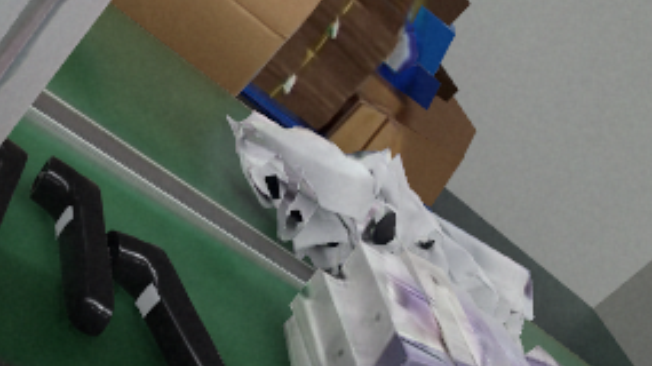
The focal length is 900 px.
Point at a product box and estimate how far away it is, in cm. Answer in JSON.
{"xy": [392, 341], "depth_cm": 65.6}
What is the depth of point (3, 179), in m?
0.59
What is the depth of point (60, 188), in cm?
65.1
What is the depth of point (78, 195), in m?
0.65
